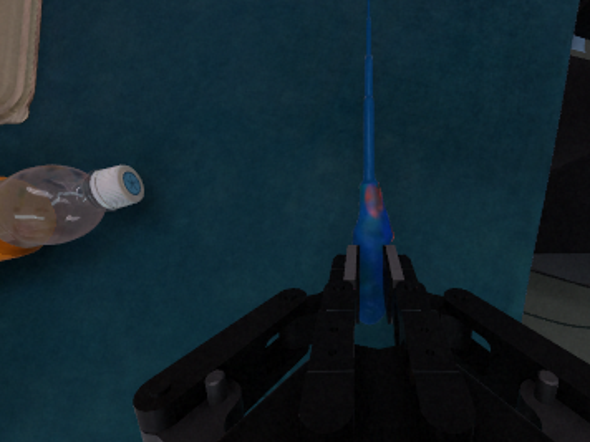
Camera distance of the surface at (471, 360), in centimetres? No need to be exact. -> roughly 11 cm
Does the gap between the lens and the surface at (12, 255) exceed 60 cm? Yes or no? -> no
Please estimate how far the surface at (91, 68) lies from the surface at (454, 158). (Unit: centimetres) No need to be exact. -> roughly 33 cm
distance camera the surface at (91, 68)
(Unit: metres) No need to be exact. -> roughly 0.32 m
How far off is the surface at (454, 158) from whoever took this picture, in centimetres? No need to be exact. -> roughly 24 cm
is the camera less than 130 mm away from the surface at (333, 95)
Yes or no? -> no
